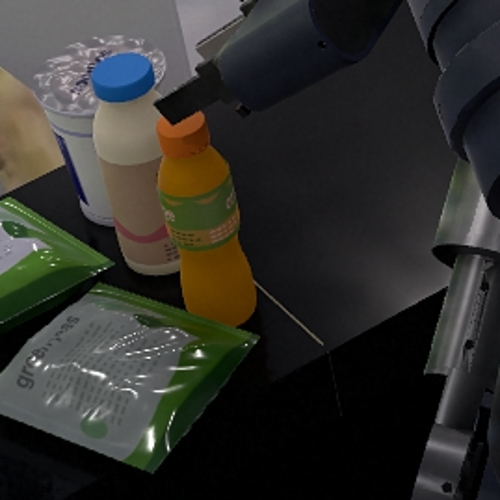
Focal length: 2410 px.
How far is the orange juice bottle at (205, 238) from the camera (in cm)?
155.5
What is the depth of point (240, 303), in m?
1.582
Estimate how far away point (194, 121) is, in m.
1.523
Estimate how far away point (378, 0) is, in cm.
137.1
